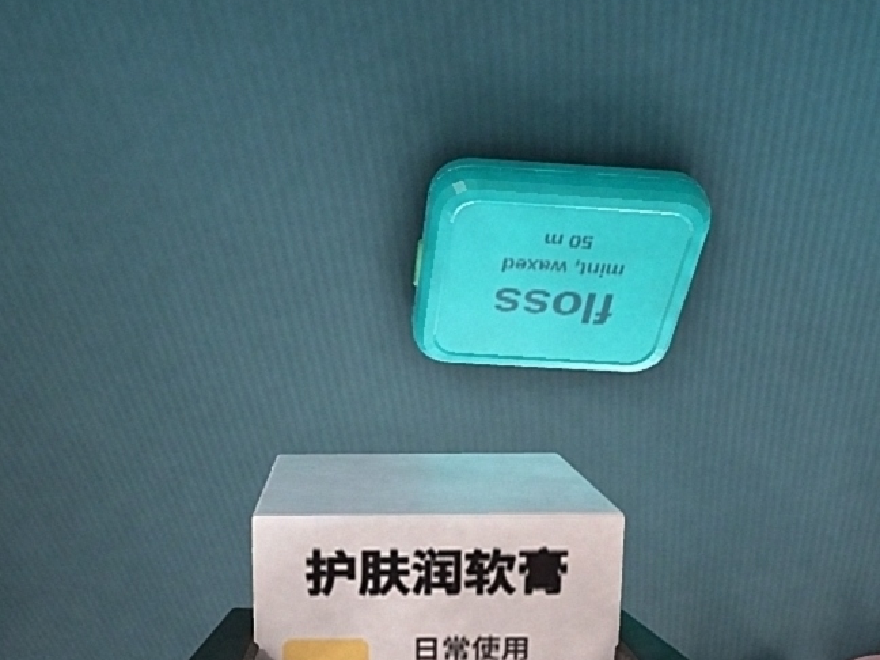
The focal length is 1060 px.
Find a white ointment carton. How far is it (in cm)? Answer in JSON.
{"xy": [420, 641], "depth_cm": 13.2}
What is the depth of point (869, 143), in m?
0.198
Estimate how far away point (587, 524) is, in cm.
12.9
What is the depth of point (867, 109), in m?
0.193
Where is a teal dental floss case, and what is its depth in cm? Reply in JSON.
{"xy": [603, 234], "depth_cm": 19.6}
